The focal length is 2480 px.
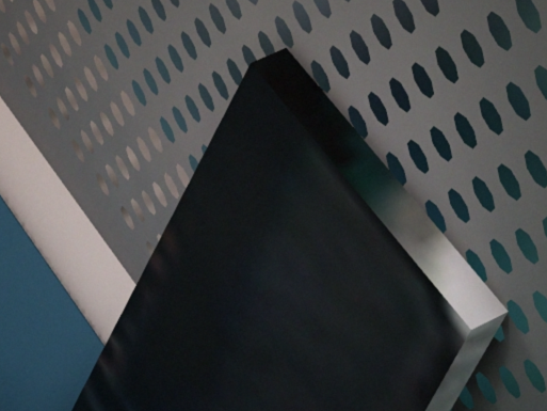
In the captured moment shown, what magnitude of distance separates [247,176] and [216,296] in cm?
3.4

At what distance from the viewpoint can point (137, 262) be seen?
22.34 inches

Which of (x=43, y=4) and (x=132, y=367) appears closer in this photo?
(x=132, y=367)

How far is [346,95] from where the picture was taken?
1.325ft

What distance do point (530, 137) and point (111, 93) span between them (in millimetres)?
189

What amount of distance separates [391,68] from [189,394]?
0.120 meters

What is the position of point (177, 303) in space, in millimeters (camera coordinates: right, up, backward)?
(-18, -19, -471)

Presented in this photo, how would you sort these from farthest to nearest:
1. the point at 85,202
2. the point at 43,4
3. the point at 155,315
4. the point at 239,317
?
1. the point at 85,202
2. the point at 43,4
3. the point at 155,315
4. the point at 239,317

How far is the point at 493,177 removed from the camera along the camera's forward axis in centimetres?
36.6

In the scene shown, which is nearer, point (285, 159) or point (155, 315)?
point (285, 159)

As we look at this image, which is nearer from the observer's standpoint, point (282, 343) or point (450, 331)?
point (450, 331)

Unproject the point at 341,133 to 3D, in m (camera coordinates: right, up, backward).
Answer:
(0.011, 0.012, -0.406)

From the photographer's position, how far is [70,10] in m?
0.522

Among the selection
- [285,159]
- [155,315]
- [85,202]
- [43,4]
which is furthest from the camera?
[85,202]

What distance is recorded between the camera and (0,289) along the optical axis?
0.572 m

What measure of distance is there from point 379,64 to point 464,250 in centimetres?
3.2

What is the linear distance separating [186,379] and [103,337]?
93 mm

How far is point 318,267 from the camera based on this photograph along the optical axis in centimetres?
41.9

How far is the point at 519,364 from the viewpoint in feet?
1.280

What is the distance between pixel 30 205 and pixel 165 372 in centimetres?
11.6

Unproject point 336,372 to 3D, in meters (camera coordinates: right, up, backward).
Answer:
(0.011, -0.029, -0.426)

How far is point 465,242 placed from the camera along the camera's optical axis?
15.24 inches

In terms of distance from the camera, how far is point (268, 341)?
44.5 cm
